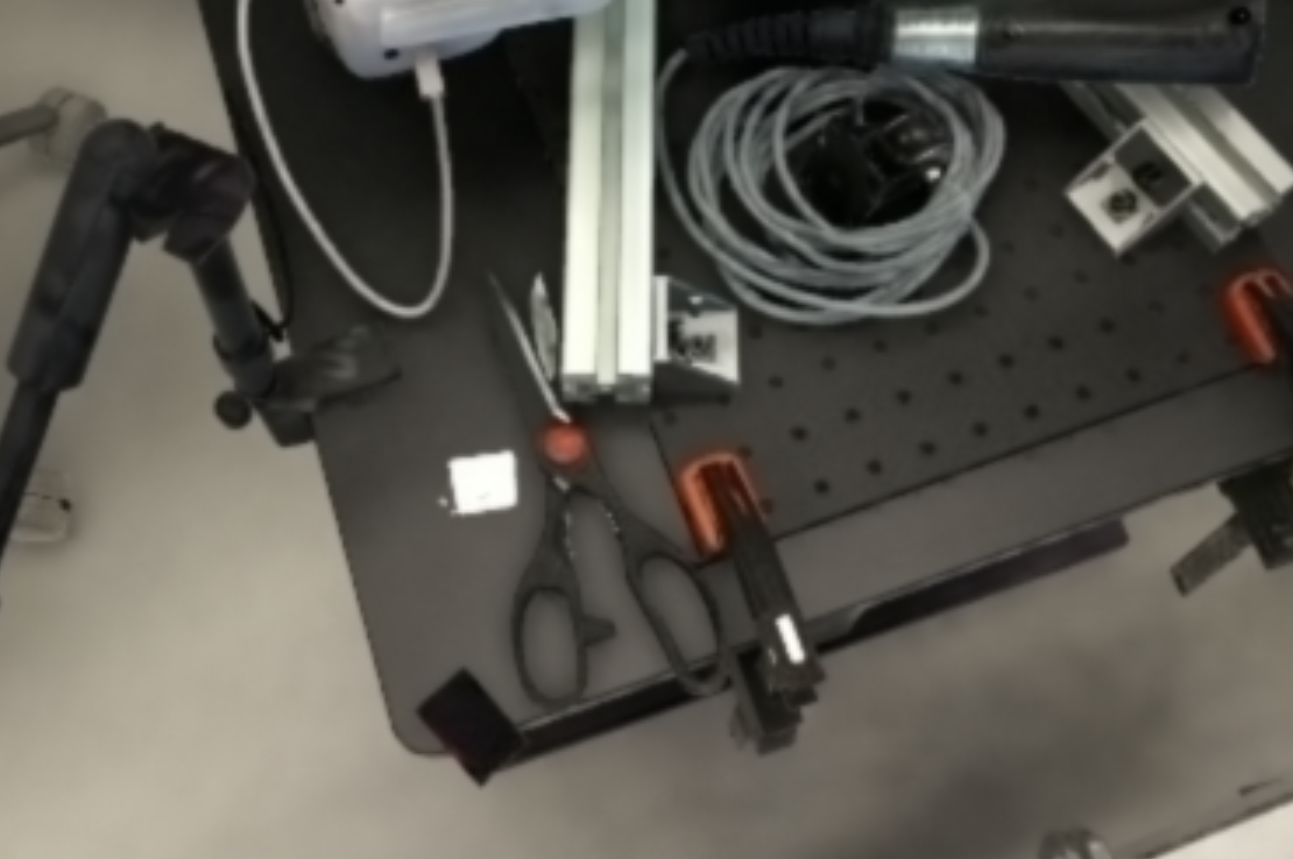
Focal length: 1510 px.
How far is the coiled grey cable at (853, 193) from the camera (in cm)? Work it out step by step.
True size ~ 14.4 cm
Edges: (664, 181), (978, 202)
Size in pixels = sqrt((978 - 664)**2 + (202 - 181)**2) = 315 px
Distance = focal length * true size / size in pixels = 1510 * 14.4 / 315 = 69.0 cm
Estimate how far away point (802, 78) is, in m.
0.724
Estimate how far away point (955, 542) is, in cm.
65.8
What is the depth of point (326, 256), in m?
0.714
